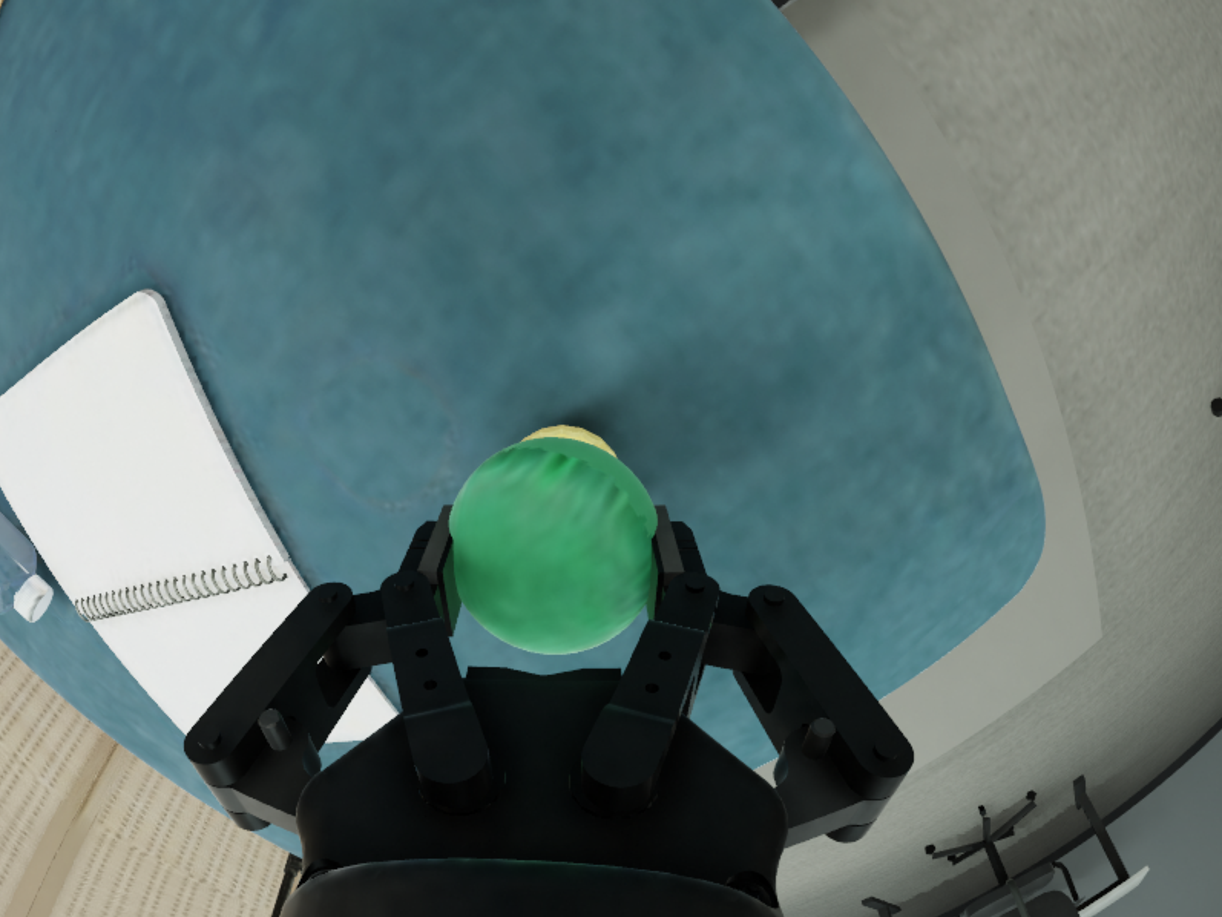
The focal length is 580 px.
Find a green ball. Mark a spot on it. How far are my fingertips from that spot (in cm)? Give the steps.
Where the fingertips would meet: at (554, 537), depth ≈ 17.5 cm
Green ball: at (563, 503), depth ≈ 14.2 cm
Forward = object depth - fingertip depth = 14.2 - 17.5 = -3.3 cm
Right of the fingertips ≈ 0.3 cm
Down from the fingertips ≈ -1.3 cm
Distance = sqrt(forward^2 + right^2 + down^2) = sqrt((-3.3)^2 + 0.3^2 + (-1.3)^2) = 3.6 cm
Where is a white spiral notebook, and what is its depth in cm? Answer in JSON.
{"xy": [94, 439], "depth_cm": 23.0}
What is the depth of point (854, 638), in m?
0.296
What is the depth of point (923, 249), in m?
0.198
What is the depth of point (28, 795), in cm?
53.8
